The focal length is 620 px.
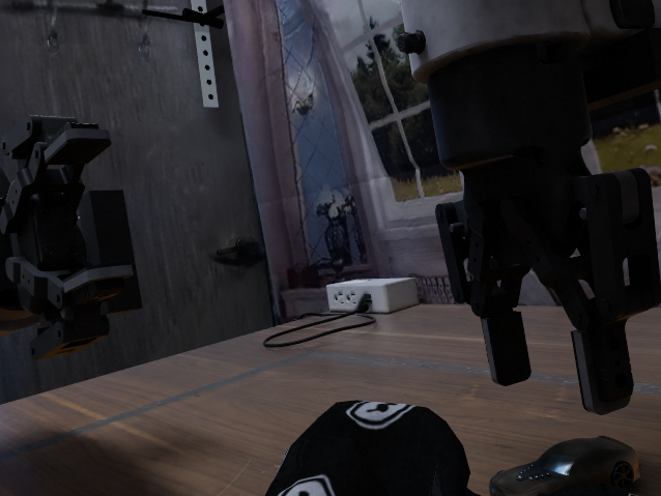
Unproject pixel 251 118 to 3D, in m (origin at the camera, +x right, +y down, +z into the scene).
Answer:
(-0.150, -0.249, 1.183)

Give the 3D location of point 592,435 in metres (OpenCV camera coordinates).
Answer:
(0.165, 0.118, 0.389)

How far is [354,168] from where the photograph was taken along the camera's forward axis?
3.433 feet

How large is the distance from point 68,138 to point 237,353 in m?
0.54

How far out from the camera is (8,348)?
6.065 ft

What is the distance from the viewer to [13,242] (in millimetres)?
385

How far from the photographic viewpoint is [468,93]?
10.91 inches

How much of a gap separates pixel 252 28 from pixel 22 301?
90.8 cm

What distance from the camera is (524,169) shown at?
28.4 centimetres

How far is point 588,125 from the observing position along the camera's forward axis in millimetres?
282

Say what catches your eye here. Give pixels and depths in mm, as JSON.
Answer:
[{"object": "white power box", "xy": [402, 294], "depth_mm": 951}]

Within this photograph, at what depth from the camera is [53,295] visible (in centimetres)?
33.7

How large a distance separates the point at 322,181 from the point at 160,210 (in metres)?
1.20

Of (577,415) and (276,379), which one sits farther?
(276,379)

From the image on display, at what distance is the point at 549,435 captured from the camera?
1.311 ft

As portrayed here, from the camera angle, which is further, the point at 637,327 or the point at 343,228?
the point at 343,228

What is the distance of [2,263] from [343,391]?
0.999 feet

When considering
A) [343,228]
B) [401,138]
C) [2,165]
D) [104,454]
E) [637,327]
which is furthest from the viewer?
[2,165]
